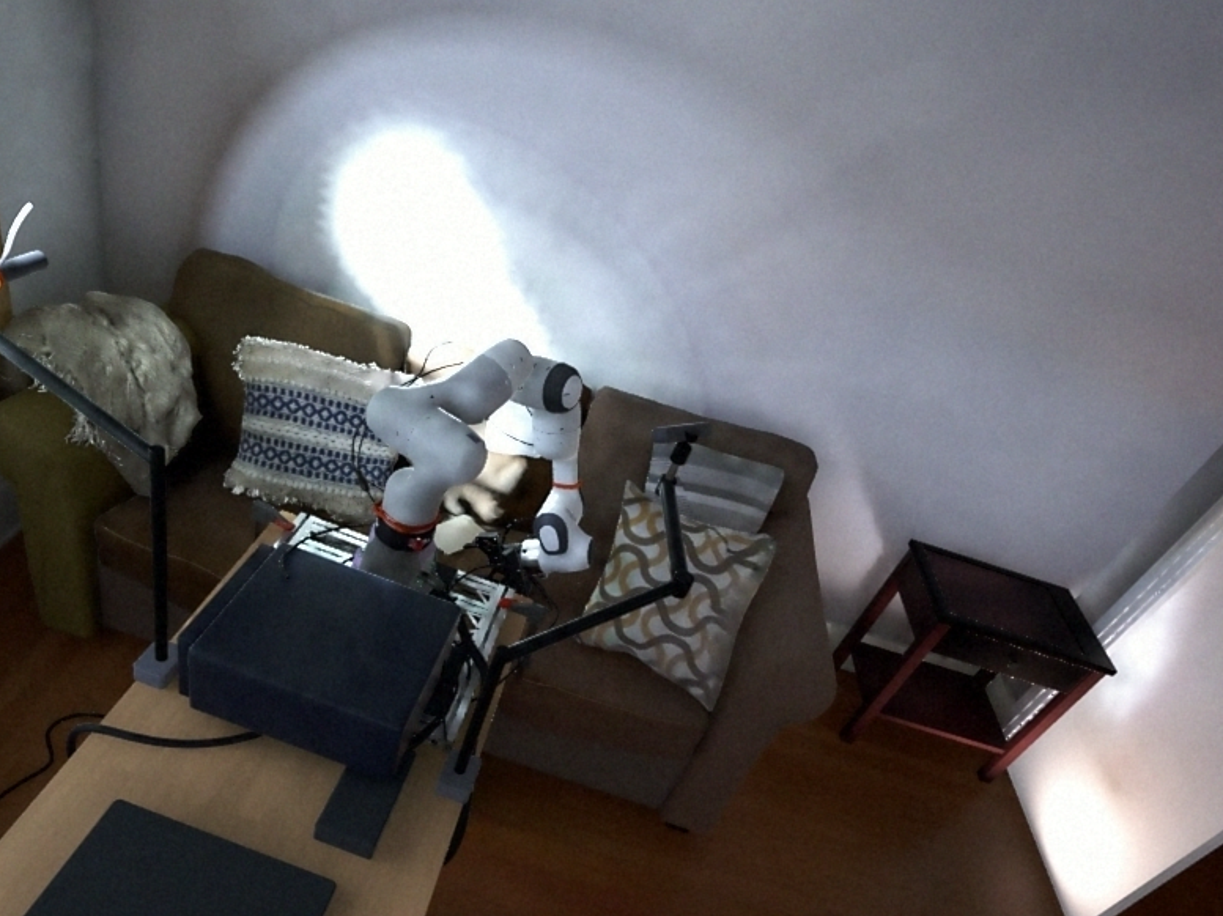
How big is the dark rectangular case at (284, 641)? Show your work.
True size ≈ 40.3 cm
Endpoints: (201, 610), (431, 696)
Apparent size = √((431 − 201)² + (696 − 610)²) = 246 px
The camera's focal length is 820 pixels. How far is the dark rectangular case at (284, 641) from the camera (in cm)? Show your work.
Depth = focal length × true size / apparent size = 820 × 40.3 / 246 = 134.3 cm
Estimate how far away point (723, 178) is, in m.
2.216
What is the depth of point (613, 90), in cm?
212.8
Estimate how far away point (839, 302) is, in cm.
237.0
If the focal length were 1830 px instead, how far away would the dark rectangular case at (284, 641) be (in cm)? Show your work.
Depth = focal length × true size / apparent size = 1830 × 40.3 / 246 = 299.8 cm
